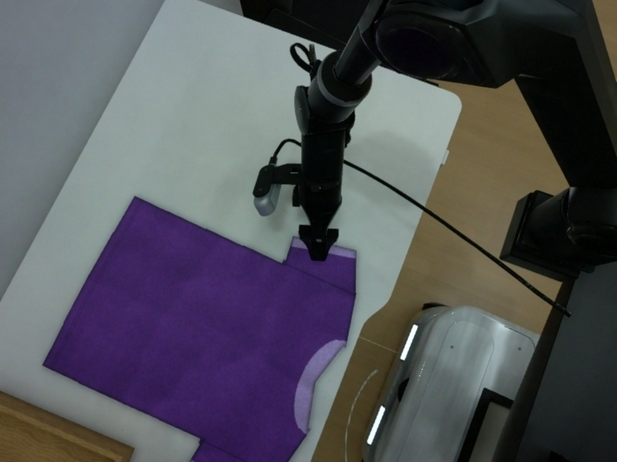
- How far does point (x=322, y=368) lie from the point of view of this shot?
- 0.677 metres
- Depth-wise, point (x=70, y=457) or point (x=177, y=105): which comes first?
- point (x=70, y=457)
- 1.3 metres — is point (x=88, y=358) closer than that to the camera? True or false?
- true
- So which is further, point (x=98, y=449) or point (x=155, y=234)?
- point (x=155, y=234)
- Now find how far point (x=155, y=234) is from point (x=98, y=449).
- 0.331 metres
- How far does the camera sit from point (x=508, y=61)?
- 0.268 metres
